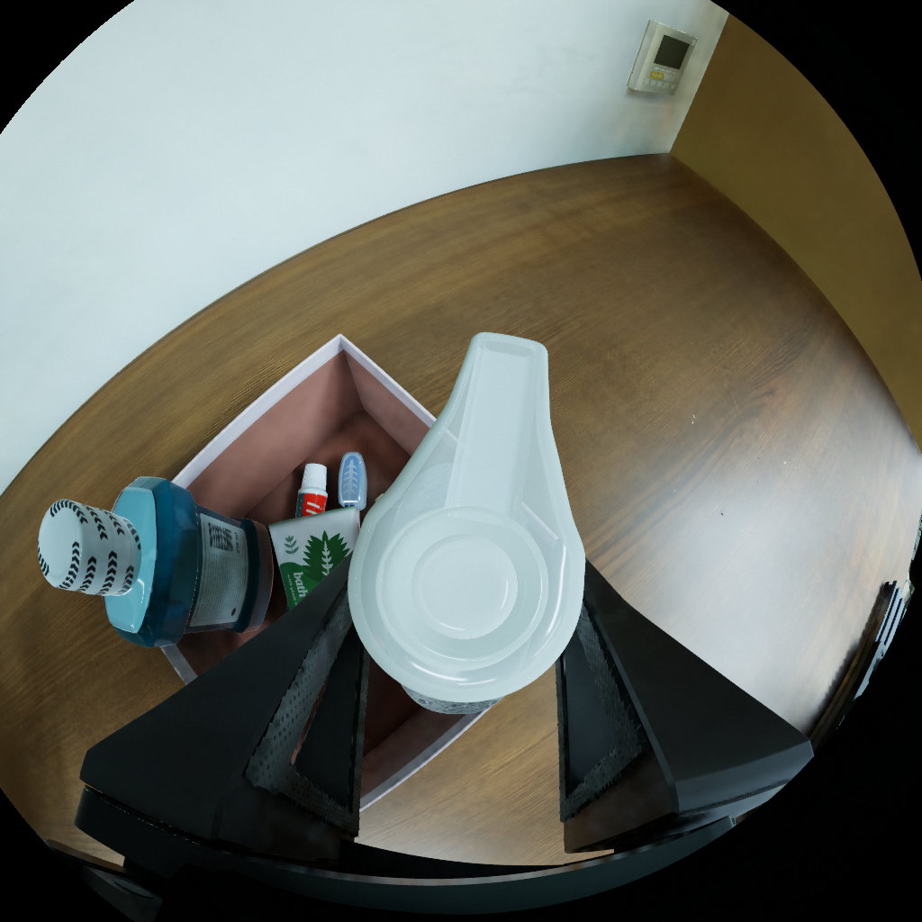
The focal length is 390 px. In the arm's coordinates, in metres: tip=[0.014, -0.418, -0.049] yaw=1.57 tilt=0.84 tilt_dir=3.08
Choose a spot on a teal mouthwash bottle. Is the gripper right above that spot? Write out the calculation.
Teal mouthwash bottle: at (235, 570)
Where the gripper would land: (460, 565)
Gap right in the picture ≈ -0.121 m
Gap up in the picture ≈ -0.003 m
Picture right, in the arm's axes = (cos(yaw), sin(yaw)) = (cos(1.57), sin(1.57)) = (0.001, 1.000)
Picture up, in the arm's axes = (-sin(yaw), cos(yaw)) = (-1.000, 0.001)
Move = gap right · picture right + gap up · picture up = -0.121 · (0.001, 1.000) + (-0.003) · (-1.000, 0.001) = (0.003, -0.121) m
Goal = tip + move = (0.014, -0.418) + (0.003, -0.121) = (0.017, -0.539) m
Distance to move = √(0.003² + (-0.121)²) = 0.121 m
Lined up (within 0.02 m)? 0.121 ≥ 0.02, so no
